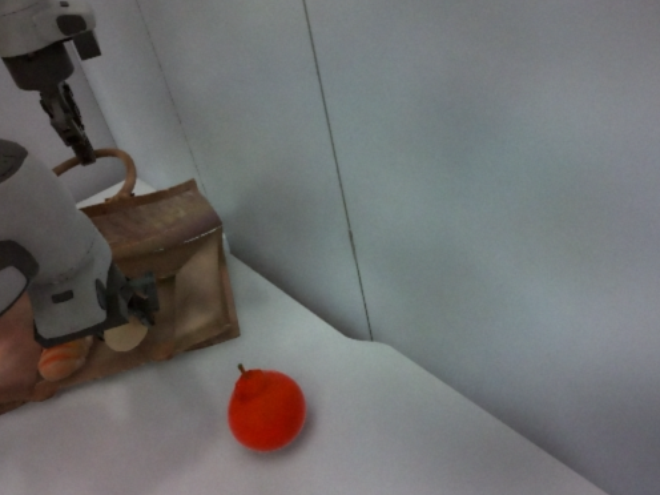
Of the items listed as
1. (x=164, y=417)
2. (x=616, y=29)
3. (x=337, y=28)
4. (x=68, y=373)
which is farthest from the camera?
(x=68, y=373)

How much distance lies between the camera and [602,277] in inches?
15.14

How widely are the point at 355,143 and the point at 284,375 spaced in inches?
10.37

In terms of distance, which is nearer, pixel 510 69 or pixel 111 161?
pixel 510 69

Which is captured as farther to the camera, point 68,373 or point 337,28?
point 68,373

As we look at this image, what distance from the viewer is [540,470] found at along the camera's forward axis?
20.86 inches

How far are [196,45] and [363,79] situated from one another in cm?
31.5

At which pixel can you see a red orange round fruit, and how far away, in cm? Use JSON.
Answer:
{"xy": [258, 406], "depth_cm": 57.6}

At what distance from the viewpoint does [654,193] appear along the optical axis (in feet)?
1.065

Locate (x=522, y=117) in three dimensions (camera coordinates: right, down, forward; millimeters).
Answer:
(126, -85, 370)

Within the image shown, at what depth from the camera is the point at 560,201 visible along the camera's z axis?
38.0 cm

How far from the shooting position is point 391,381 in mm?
649

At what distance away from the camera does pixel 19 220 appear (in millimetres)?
488

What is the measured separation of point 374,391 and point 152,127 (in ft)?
2.076

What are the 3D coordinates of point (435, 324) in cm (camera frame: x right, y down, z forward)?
(11.0, 8.0, 58.6)

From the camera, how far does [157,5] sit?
2.403 feet

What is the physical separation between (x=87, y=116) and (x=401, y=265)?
0.887 m

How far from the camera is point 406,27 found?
41.0 cm
